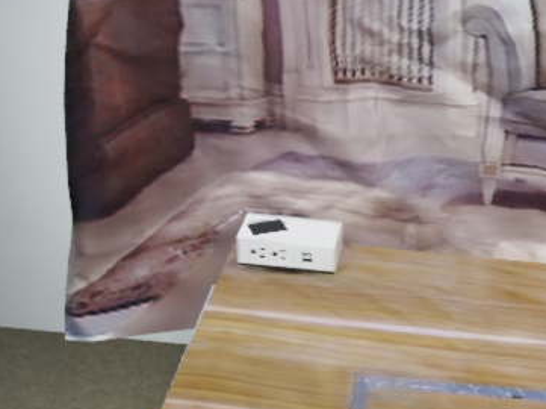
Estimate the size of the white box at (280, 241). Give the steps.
Actual span ~ 14.6 cm
Edges: (236, 237), (341, 248)
Span in the image = sqrt((341 - 236)**2 + (248 - 237)**2) = 106 px
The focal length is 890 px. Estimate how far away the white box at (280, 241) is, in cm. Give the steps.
Distance from the camera = focal length * actual span / span in the image = 890 * 14.6 / 106 = 122.6 cm
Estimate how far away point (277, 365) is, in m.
1.075
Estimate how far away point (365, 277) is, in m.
1.238
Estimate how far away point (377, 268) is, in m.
1.258
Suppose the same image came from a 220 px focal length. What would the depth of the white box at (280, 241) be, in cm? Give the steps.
Distance from the camera = focal length * actual span / span in the image = 220 * 14.6 / 106 = 30.3 cm
